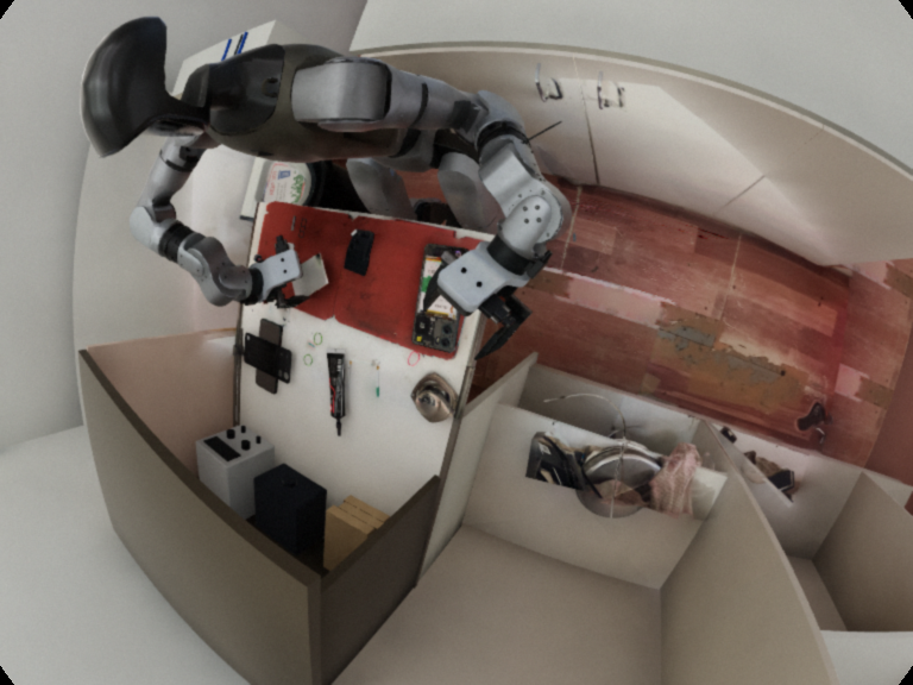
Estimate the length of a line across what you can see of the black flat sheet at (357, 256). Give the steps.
Real span ≈ 7.7 cm
Opposite edges: (355, 272), (363, 229)
Span in the image = √((363 − 355)² + (272 − 229)²) = 44 px
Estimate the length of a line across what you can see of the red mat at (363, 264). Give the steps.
Real span ≈ 19.9 cm
Opposite edges: (350, 327), (373, 217)
Span in the image = √((373 − 350)² + (327 − 217)²) = 112 px
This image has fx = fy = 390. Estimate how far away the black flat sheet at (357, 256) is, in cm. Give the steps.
Depth = focal length × real span ÷ span in the image = 390 × 7.7 ÷ 44 = 68.2 cm
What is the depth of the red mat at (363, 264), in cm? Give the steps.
Depth = focal length × real span ÷ span in the image = 390 × 19.9 ÷ 112 = 69.3 cm
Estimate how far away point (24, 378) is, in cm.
60.6
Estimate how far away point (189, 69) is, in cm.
76.2
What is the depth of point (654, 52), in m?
0.375
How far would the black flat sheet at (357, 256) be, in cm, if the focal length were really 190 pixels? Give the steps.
Depth = focal length × real span ÷ span in the image = 190 × 7.7 ÷ 44 = 33.2 cm
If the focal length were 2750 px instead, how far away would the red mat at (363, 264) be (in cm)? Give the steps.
Depth = focal length × real span ÷ span in the image = 2750 × 19.9 ÷ 112 = 488.6 cm
